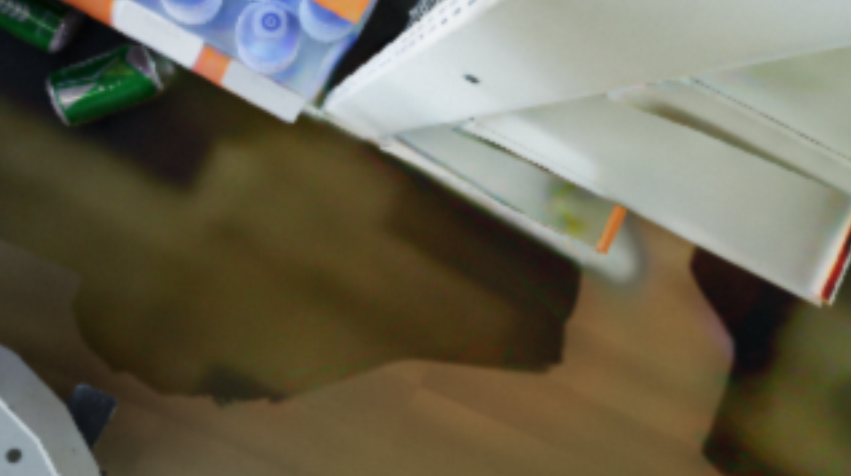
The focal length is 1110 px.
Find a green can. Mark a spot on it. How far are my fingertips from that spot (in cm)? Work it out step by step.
Where the fingertips would meet: pixel (544, 108), depth ≈ 7.4 cm
Green can: pixel (105, 76), depth ≈ 121.5 cm
Ahead = object depth − fingertip depth = 121.5 − 7.4 = 114.1 cm
Right of the fingertips ≈ -48.6 cm
Down from the fingertips ≈ -6.1 cm
Distance = √(ahead² + right² + down²) = √(114.1² + (-48.6)² + (-6.1)²) = 124.2 cm
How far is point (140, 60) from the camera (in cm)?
122.8
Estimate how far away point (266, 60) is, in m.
1.058
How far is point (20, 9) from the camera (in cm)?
119.6
